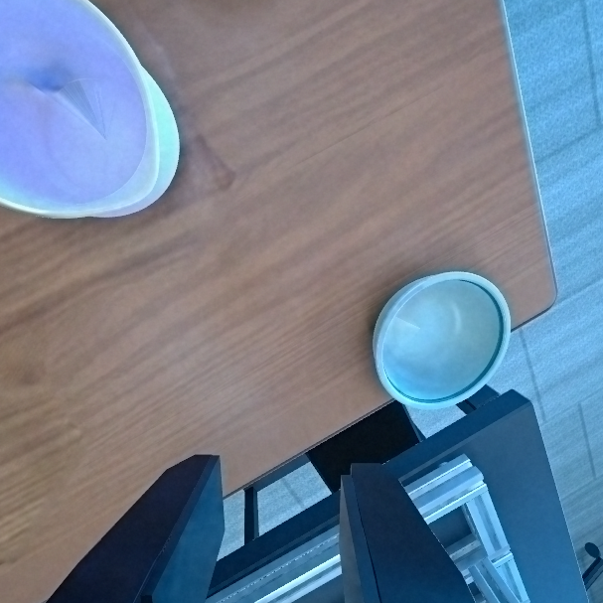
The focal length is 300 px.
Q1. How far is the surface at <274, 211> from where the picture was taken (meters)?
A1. 0.136 meters

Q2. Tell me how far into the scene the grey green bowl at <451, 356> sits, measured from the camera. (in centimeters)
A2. 16.9 centimeters

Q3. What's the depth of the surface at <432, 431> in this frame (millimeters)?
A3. 1131 millimeters

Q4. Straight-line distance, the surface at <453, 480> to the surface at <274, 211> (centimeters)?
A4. 23.6 centimeters

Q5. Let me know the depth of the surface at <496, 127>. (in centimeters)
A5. 14.3 centimeters

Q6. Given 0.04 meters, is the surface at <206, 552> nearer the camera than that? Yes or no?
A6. no

